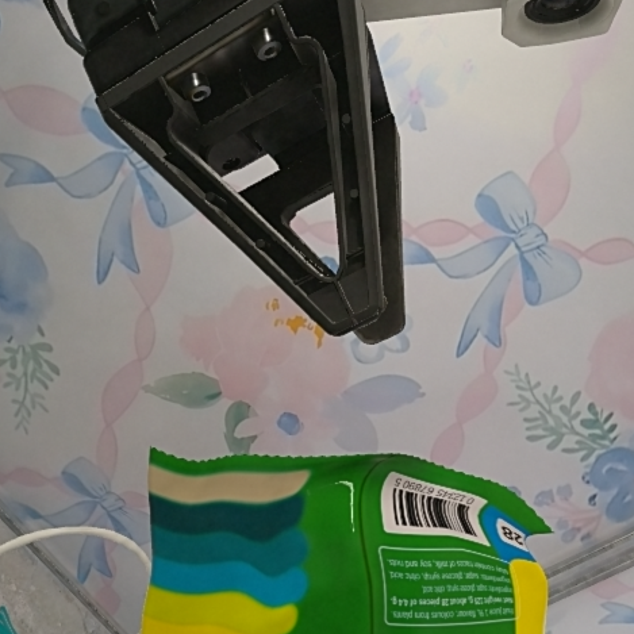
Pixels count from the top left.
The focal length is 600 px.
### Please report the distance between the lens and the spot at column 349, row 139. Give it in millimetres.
I'd estimate 157 mm.

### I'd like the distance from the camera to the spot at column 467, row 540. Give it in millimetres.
It's 164 mm away.

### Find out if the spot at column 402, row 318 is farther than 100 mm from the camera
yep

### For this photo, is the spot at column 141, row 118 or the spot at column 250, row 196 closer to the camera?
That would be the spot at column 141, row 118.

